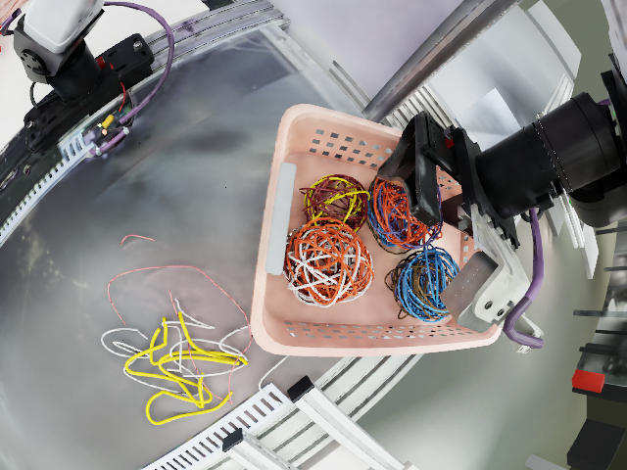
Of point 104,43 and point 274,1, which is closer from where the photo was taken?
point 104,43

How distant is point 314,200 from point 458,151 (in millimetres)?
143

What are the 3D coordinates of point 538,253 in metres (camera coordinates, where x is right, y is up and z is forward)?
(0.152, -0.012, 0.140)

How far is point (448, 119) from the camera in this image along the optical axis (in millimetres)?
394

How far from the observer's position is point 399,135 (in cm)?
25.2

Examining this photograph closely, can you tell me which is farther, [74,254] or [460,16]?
[74,254]

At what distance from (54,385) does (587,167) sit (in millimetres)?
550

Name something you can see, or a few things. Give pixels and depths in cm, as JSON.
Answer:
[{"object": "maroon-yellow wire ball", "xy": [315, 189], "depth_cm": 26.8}, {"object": "orange-white wire ball", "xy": [313, 294], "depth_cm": 24.4}, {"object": "blue-brown wire ball", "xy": [410, 268], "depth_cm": 27.9}]

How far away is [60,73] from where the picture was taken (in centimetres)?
16.1

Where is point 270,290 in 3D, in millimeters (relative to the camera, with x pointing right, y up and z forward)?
(-45, -58, 280)

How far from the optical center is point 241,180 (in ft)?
0.945

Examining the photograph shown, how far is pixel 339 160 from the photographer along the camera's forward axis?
1.033 ft

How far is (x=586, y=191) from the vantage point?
0.429 ft

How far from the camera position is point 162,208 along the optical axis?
0.261 meters

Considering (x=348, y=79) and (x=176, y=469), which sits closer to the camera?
(x=176, y=469)

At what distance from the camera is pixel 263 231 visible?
0.679ft

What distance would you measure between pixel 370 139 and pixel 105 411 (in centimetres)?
43.9

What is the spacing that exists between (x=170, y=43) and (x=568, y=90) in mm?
1414
